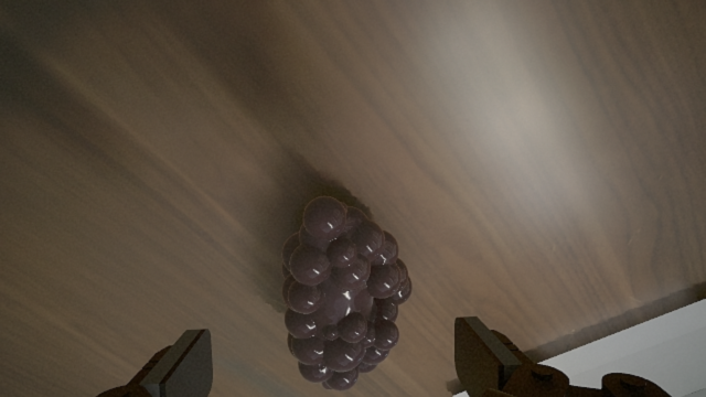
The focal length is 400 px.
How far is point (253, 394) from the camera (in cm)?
31.7
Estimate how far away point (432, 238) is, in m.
0.25
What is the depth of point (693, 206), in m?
0.26
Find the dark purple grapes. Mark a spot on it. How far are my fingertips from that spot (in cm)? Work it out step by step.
Where the fingertips would meet: at (335, 341), depth ≈ 14.7 cm
Dark purple grapes: at (332, 334), depth ≈ 20.7 cm
Ahead = object depth - fingertip depth = 20.7 - 14.7 = 6.0 cm
Right of the fingertips ≈ -0.4 cm
Down from the fingertips ≈ 1.8 cm
Distance = √(ahead² + right² + down²) = √(6.0² + (-0.4)² + 1.8²) = 6.3 cm
